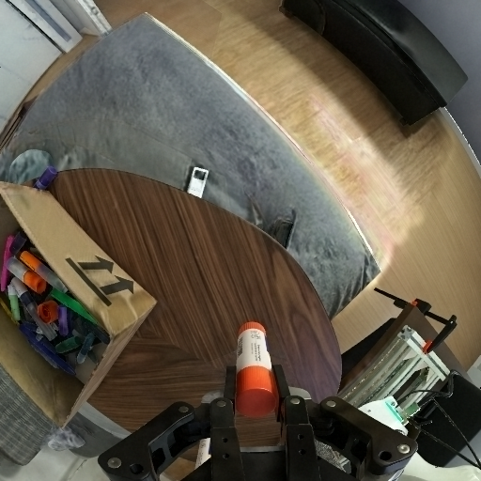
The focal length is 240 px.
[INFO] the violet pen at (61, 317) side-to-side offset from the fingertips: 22.7 centimeters left
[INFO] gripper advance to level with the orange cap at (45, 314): 7.4 centimeters
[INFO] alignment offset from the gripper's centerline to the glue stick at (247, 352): 0.4 centimeters left, 1.1 centimeters up
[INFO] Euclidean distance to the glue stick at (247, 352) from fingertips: 2.0 centimeters
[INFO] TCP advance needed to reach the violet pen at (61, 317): 7.8 centimeters
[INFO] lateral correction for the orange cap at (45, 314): 25.3 centimeters left
